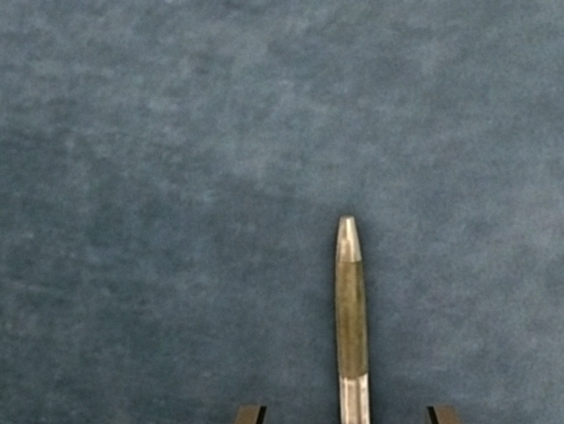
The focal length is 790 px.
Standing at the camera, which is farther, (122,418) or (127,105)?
(122,418)

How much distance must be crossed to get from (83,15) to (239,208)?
0.267 ft

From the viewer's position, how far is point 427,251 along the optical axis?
26.8 centimetres

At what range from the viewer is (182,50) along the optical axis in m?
0.262

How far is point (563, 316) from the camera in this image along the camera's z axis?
269 mm

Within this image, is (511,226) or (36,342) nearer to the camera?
(511,226)

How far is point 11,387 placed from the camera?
11.38 inches

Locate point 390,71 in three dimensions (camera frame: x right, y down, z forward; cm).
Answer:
(3.6, -4.6, 25.8)

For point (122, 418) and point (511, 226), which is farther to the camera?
point (122, 418)

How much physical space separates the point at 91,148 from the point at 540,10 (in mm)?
156

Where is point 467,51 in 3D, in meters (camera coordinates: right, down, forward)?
(0.061, -0.053, 0.255)

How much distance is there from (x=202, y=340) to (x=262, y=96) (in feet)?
0.285

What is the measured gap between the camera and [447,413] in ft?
0.618

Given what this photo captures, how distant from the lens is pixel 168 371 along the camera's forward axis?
0.283 m

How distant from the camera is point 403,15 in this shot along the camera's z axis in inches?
10.01

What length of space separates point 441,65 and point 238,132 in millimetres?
71

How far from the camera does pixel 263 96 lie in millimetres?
263

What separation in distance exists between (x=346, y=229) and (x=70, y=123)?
3.89 inches

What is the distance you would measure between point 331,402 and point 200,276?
0.064 metres

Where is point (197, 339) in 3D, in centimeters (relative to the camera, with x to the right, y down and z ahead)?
(-2.9, 4.4, 28.0)

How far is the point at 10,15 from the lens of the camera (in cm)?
26.5
